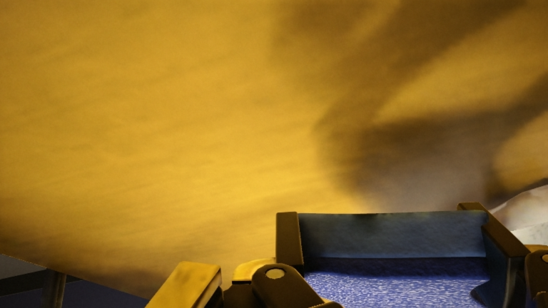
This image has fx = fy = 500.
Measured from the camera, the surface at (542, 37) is 136 mm away.
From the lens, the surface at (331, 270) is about 150 mm away.
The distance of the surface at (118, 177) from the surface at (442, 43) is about 126 mm.
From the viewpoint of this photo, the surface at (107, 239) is 249 mm away.
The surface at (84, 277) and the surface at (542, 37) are 275 mm apart.
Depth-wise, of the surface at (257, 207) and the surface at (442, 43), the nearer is the surface at (442, 43).
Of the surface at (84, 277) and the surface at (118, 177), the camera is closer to the surface at (118, 177).
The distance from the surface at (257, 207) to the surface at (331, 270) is 80 mm.
